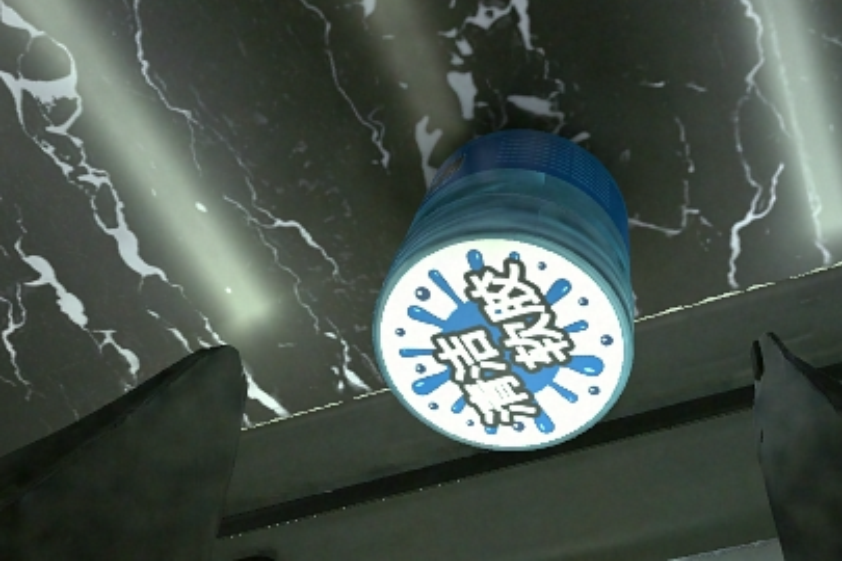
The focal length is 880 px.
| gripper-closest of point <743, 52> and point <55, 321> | point <743, 52> |
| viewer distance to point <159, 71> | 260 mm |
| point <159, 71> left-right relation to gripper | left |
